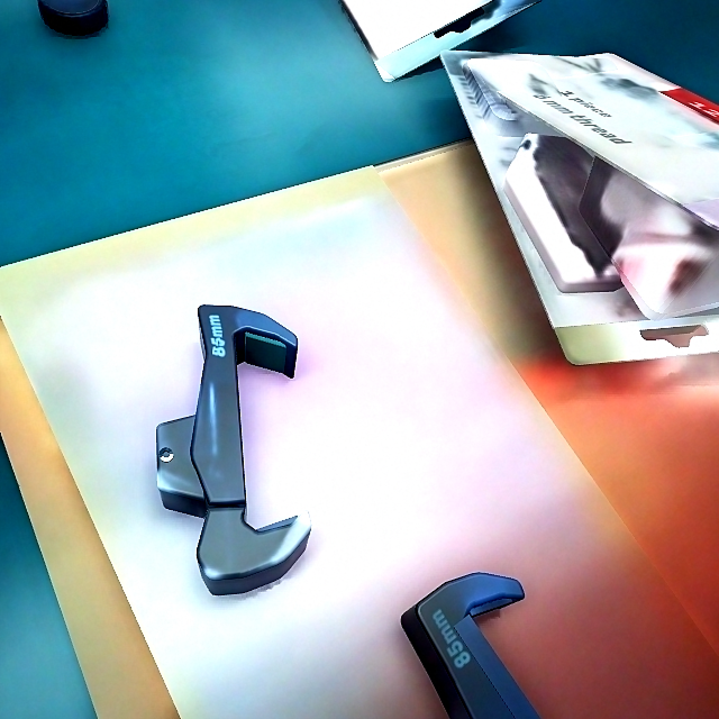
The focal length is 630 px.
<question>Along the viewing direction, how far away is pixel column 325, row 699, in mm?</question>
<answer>196 millimetres from the camera.</answer>
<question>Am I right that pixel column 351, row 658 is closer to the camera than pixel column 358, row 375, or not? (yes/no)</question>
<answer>Yes</answer>
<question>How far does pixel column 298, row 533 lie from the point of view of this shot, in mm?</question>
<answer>194 millimetres from the camera.</answer>
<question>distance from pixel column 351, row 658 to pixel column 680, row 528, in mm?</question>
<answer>Close to 141 millimetres.</answer>
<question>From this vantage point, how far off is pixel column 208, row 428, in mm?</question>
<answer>Somewhere near 204 millimetres.</answer>
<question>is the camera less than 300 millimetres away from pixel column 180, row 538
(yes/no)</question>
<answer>Yes</answer>
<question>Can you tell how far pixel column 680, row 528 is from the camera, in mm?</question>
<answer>Roughly 250 millimetres from the viewpoint.</answer>
